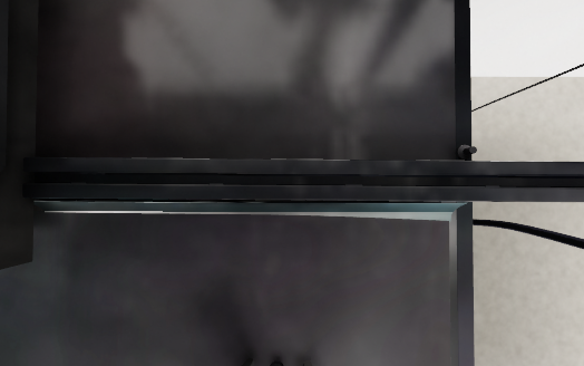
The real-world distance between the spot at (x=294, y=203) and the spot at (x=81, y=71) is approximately 146 millimeters.
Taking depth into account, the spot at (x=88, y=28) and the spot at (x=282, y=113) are 124 millimeters apart.
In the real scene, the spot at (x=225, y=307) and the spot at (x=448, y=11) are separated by 213 millimeters, point to point.
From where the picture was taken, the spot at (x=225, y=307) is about 124 millimeters away.
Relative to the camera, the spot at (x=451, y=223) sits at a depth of 121 millimeters.
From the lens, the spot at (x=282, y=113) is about 129 millimeters away.
